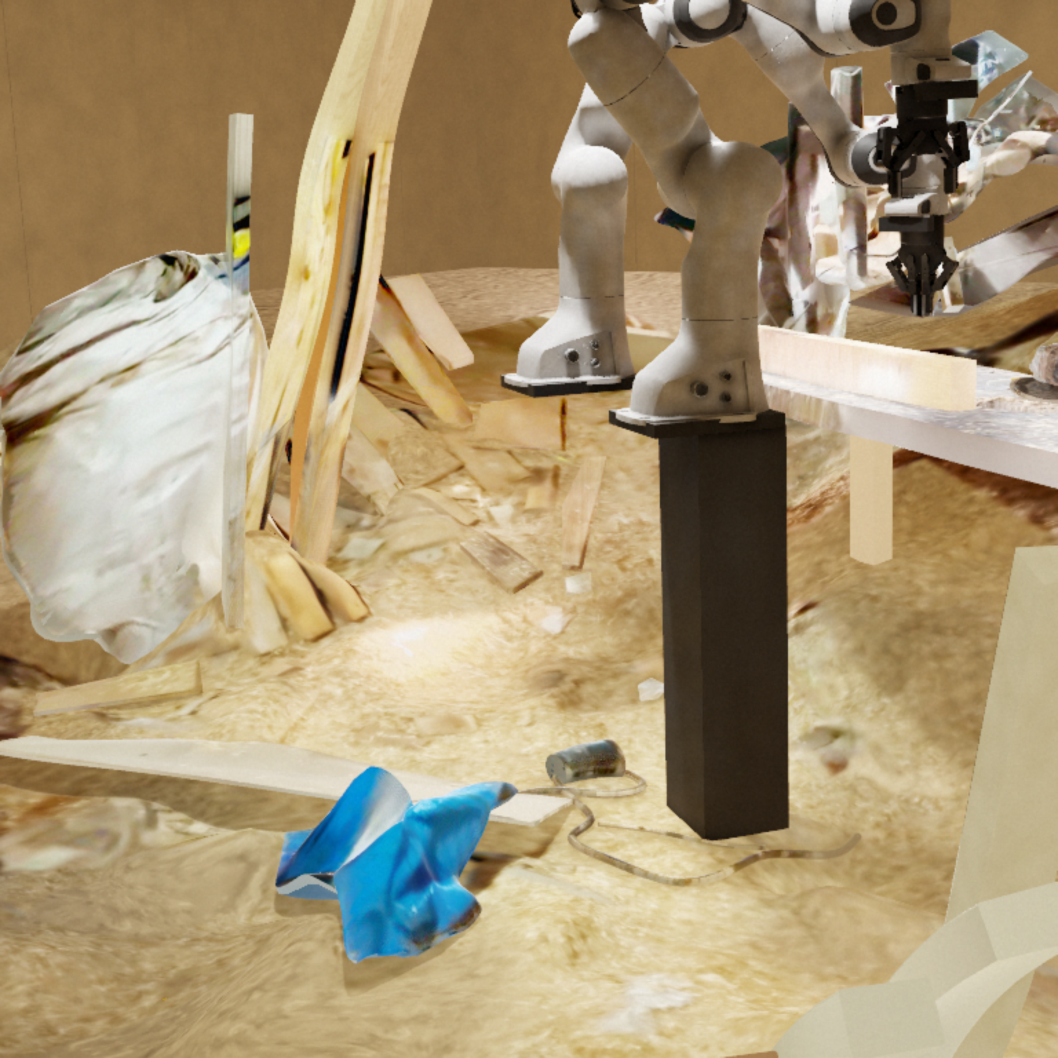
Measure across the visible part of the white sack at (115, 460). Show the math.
True size ≈ 71.4 cm
Edges: (115, 270), (115, 657)
Apparent size = 657 − 270 = 387 px
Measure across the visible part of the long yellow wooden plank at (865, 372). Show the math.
True size ≈ 8.2 cm
Edges: (862, 393), (870, 343)
Apparent size = √((870 − 862)² + (393 − 343)²) = 51 px
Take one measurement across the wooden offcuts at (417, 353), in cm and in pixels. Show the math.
True size ≈ 17.0 cm
Edges: (396, 367), (455, 329)
Apparent size = √((455 − 396)² + (367 − 329)²) = 70 px
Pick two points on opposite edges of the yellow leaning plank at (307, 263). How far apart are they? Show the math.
True size ≈ 7.9 cm
Edges: (289, 260), (331, 269)
Apparent size = √((331 − 289)² + (269 − 260)²) = 43 px
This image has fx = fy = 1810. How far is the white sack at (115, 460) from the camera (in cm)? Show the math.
Distance = focal length × true size ÷ apparent size = 1810 × 71.4 ÷ 387 = 333.9 cm
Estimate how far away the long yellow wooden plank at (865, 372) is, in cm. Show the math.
Distance = focal length × true size ÷ apparent size = 1810 × 8.2 ÷ 51 = 291.0 cm
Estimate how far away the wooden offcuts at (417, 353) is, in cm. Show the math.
Distance = focal length × true size ÷ apparent size = 1810 × 17.0 ÷ 70 = 439.6 cm
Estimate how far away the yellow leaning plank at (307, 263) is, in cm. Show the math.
Distance = focal length × true size ÷ apparent size = 1810 × 7.9 ÷ 43 = 332.5 cm
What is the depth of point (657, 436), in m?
2.519
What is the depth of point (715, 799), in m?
2.676
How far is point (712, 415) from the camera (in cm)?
255.9
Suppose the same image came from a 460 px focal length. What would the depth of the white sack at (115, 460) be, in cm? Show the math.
Distance = focal length × true size ÷ apparent size = 460 × 71.4 ÷ 387 = 84.9 cm
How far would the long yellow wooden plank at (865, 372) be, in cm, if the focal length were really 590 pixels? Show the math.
Distance = focal length × true size ÷ apparent size = 590 × 8.2 ÷ 51 = 94.9 cm
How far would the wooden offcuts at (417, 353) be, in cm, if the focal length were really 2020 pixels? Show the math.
Distance = focal length × true size ÷ apparent size = 2020 × 17.0 ÷ 70 = 490.6 cm
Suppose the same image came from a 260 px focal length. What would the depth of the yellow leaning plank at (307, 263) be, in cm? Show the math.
Distance = focal length × true size ÷ apparent size = 260 × 7.9 ÷ 43 = 47.8 cm
